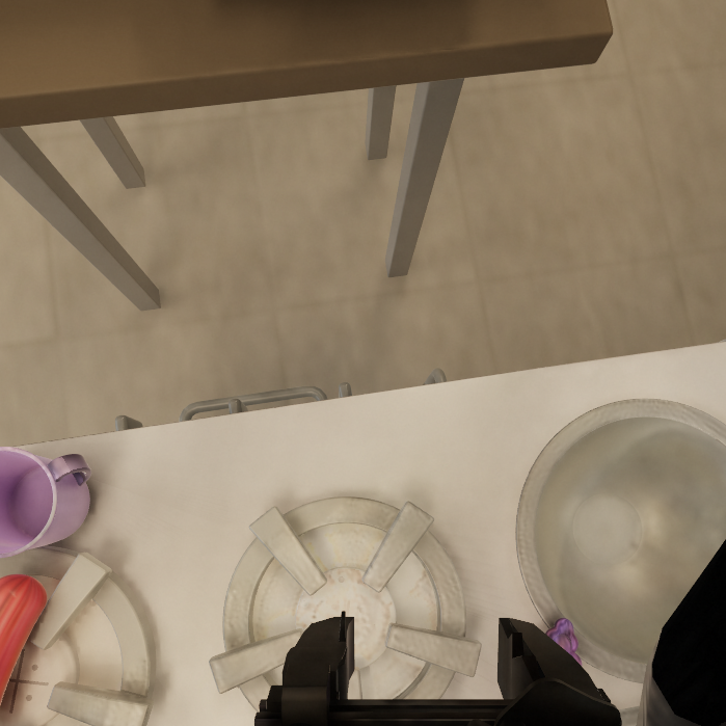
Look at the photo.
Query: Has pixel (x=397, y=484) got more than 700 mm of space between it and the camera?
(A) No
(B) Yes
Result: (A) No
Query: Distance from camera: which is greater, pixel (x=587, y=701) or pixel (x=456, y=523)?
(A) pixel (x=587, y=701)
(B) pixel (x=456, y=523)
Result: (B) pixel (x=456, y=523)
Query: Please tell me the depth of pixel (x=314, y=611) as seen from the camera.
(A) 52 mm
(B) 93 mm
(C) 166 mm
(D) 294 mm
Result: (D) 294 mm
Query: How far back from the lens is pixel (x=170, y=80)?
(A) 268 mm
(B) 149 mm
Result: (A) 268 mm
Query: Please report the distance between the lens and pixel (x=142, y=503).
(A) 628 mm
(B) 160 mm
(C) 317 mm
(D) 80 mm
Result: (C) 317 mm
Query: Can you tell how far pixel (x=494, y=3) is from the camera?
(A) 283 mm
(B) 172 mm
Result: (A) 283 mm
